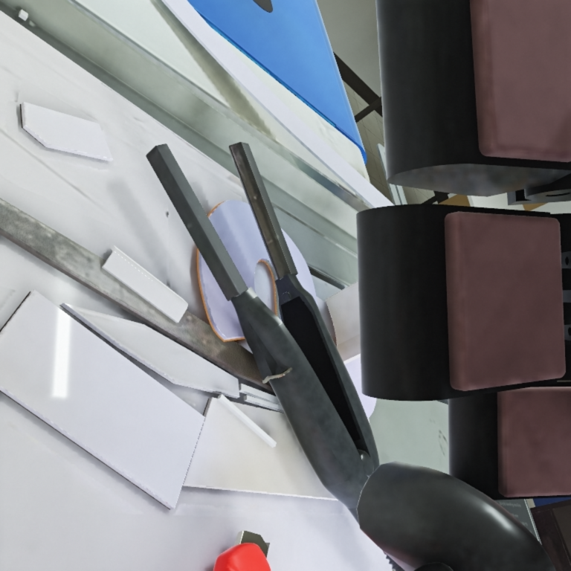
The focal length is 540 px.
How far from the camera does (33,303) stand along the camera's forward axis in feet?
0.82

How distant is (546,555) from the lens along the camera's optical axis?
0.11 meters

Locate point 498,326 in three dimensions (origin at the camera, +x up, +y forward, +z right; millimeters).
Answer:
(-5, 73, 29)

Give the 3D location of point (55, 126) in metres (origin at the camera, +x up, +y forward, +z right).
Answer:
(0.091, 0.309, -0.131)

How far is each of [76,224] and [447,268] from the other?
26.1cm

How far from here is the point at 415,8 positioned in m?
0.07

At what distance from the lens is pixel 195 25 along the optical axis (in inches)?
23.88

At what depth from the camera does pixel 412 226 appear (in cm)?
7.2

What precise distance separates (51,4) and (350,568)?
15.68 inches

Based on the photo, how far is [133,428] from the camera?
26.0 centimetres

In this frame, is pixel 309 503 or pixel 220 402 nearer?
pixel 220 402

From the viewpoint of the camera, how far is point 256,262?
39.7cm

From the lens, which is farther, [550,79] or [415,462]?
[415,462]

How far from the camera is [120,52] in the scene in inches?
14.71

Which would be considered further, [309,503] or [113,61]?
[113,61]

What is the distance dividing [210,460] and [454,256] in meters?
0.24

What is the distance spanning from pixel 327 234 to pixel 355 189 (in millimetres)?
129
